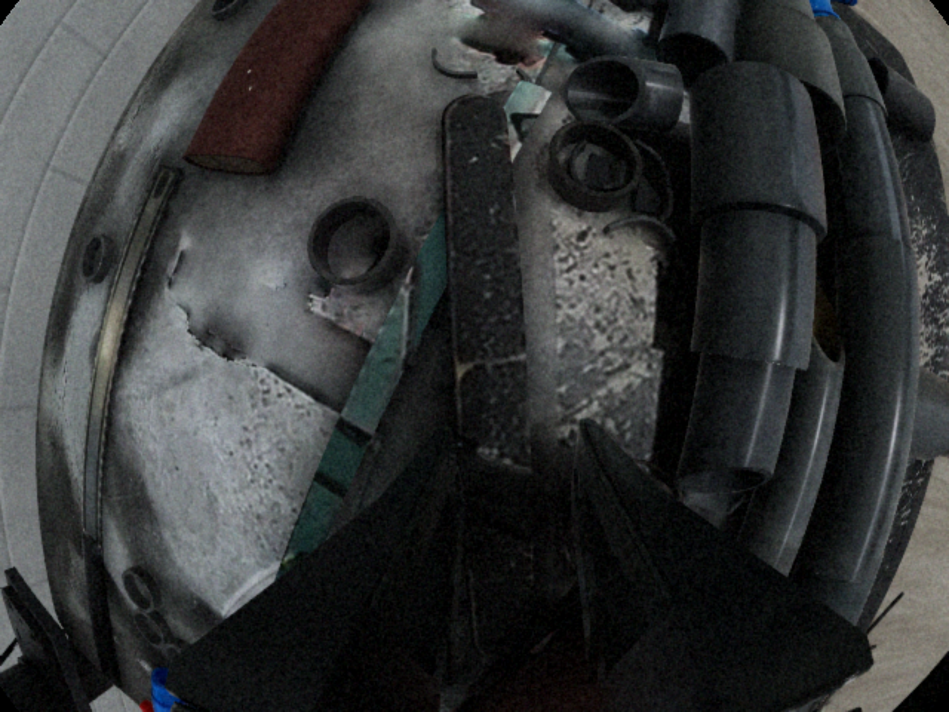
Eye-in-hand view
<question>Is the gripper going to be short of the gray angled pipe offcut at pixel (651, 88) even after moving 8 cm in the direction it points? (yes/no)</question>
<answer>no</answer>
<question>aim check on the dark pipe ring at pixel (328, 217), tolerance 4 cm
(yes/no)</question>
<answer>no</answer>
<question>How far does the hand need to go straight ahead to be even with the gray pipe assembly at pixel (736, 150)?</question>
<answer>2.1 cm along the approach axis.</answer>
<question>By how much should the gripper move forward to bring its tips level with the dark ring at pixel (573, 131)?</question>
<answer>Approximately 5.3 cm.</answer>
